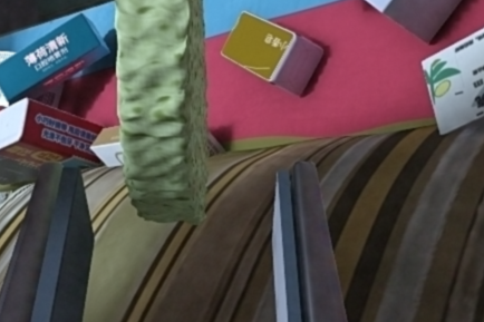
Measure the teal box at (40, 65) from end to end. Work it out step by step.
Real size ~ 7.2 cm
Endpoints: (1, 90), (97, 30)
Size in pixels = sqrt((97 - 1)**2 + (90 - 30)**2) = 113 px
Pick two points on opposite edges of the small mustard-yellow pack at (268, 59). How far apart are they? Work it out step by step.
Real size ~ 2.6 cm
Endpoints: (259, 77), (284, 28)
Size in pixels = sqrt((284 - 259)**2 + (77 - 28)**2) = 55 px
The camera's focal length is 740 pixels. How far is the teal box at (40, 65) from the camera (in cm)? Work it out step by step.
Distance = focal length * real size / size in pixels = 740 * 7.2 / 113 = 47.2 cm
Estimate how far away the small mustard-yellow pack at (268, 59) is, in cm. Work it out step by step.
Distance = focal length * real size / size in pixels = 740 * 2.6 / 55 = 35.0 cm
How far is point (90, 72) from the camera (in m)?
0.513
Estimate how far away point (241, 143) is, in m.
0.372
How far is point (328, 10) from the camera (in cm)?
35.8
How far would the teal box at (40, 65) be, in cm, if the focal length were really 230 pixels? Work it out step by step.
Distance = focal length * real size / size in pixels = 230 * 7.2 / 113 = 14.7 cm
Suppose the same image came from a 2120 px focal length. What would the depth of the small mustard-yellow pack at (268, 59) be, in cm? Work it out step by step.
Distance = focal length * real size / size in pixels = 2120 * 2.6 / 55 = 100.2 cm
